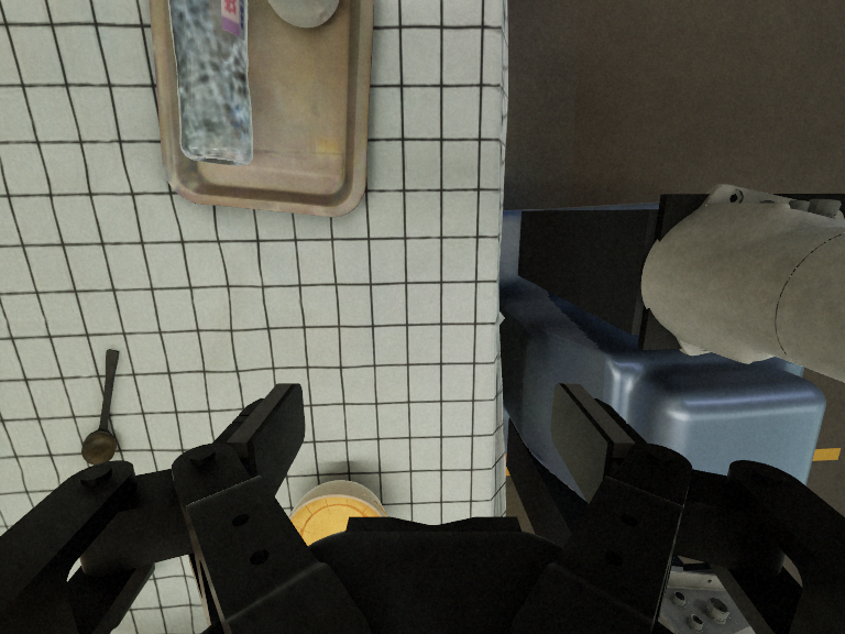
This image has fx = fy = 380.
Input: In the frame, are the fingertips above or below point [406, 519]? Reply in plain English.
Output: In the frame, the fingertips are above point [406, 519].
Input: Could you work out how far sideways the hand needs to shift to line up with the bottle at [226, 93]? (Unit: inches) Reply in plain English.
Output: Centering the tool tip on the bottle at [226, 93] calls for a sideways translation of 6.3 inches left.
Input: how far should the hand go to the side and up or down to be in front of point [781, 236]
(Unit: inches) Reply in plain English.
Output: The horizontal and vertical correction to target point [781, 236] is 11.3 inches right and 1.9 inches up.
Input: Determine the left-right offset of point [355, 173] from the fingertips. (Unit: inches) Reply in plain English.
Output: The left/right gap between the gripper fingers and point [355, 173] measures 2.6 inches left.
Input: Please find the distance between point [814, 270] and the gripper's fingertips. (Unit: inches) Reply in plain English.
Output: The gap from the gripper tips to point [814, 270] is around 12.1 inches.
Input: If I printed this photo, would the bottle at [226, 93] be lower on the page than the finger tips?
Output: No.
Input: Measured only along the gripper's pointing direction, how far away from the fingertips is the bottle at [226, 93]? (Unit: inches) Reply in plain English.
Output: Measured along the approach axis, the fingertips are short of the bottle at [226, 93] by 8.6 inches.
